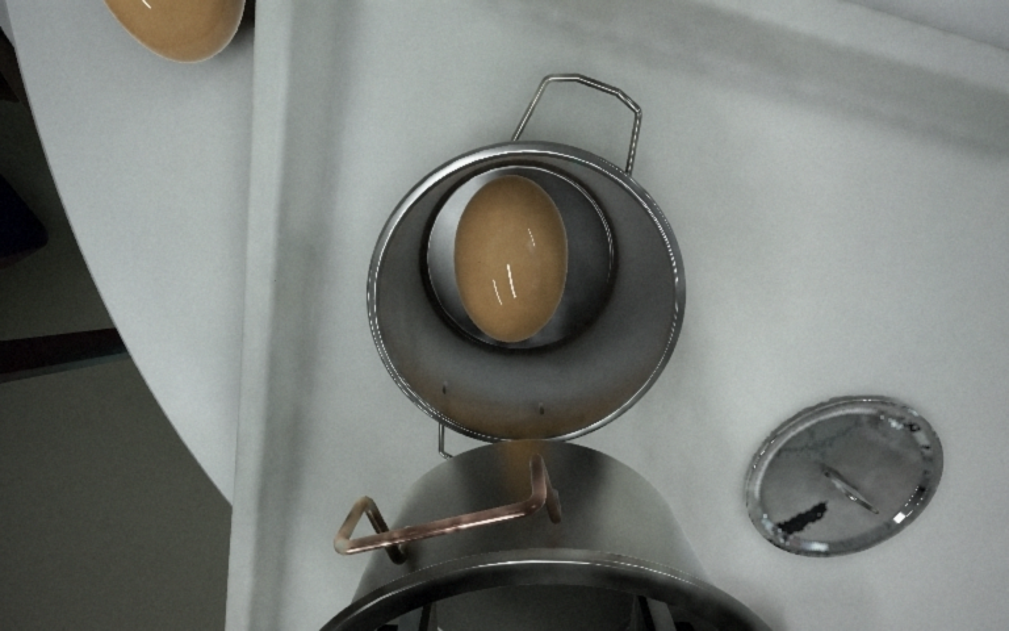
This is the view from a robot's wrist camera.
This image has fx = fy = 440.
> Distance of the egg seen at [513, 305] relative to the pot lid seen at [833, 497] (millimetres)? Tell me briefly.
Roughly 216 mm in a straight line.
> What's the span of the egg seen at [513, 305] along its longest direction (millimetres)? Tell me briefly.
Estimated 61 mm.
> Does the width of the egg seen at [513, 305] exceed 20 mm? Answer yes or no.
yes
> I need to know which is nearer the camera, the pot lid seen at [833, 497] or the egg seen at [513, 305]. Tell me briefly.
That would be the egg.
